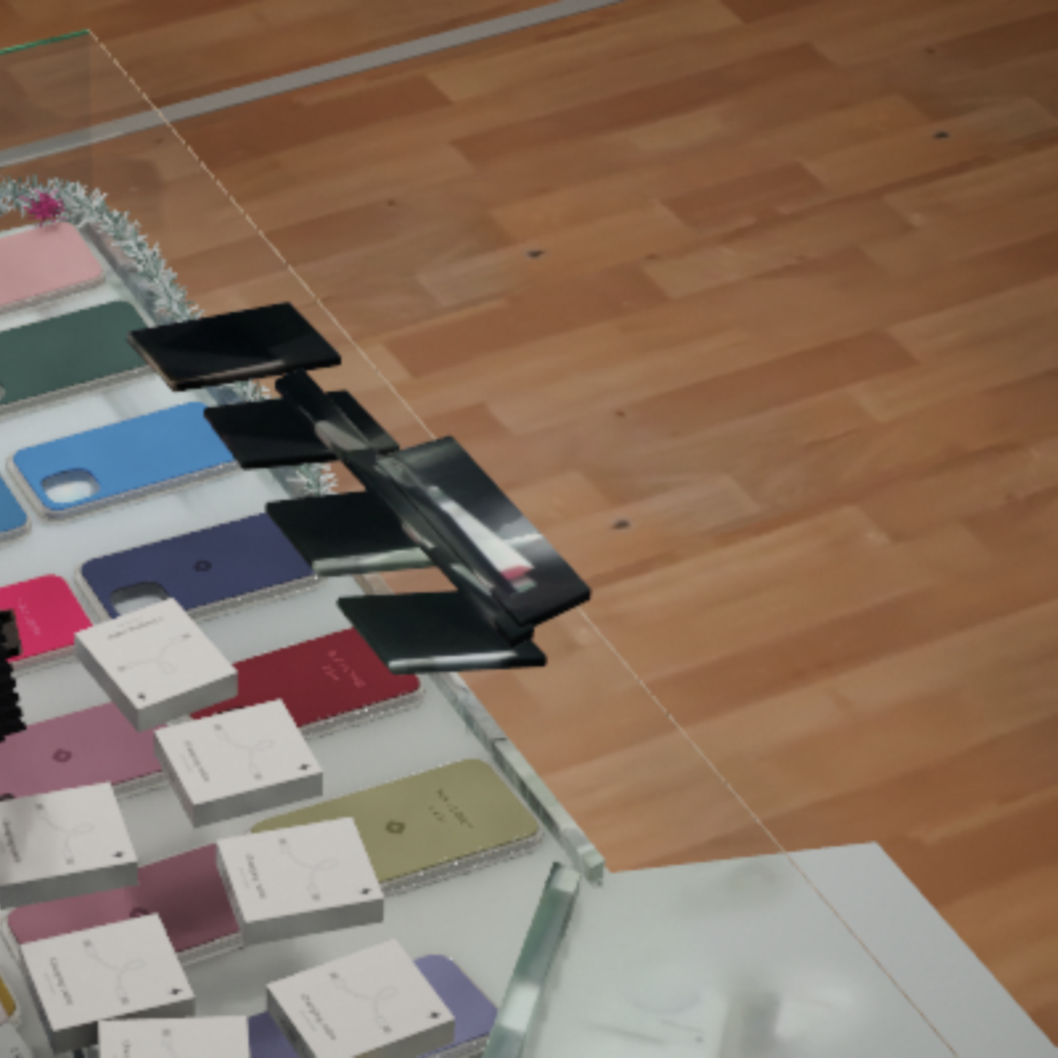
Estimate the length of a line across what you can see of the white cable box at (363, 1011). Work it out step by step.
True size ≈ 8.2 cm
Edge pixels: (288, 1039), (430, 988)
Size in pixels = sqrt((430 - 288)^2 + (1039 - 988)^2) = 151 px
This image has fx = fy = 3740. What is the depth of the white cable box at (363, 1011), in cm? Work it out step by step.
Distance = focal length * true size / size in pixels = 3740 * 8.2 / 151 = 203.1 cm
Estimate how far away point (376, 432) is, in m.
2.410
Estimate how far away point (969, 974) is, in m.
2.294
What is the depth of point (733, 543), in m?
3.891
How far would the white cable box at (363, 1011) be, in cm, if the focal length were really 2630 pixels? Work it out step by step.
Distance = focal length * true size / size in pixels = 2630 * 8.2 / 151 = 142.8 cm
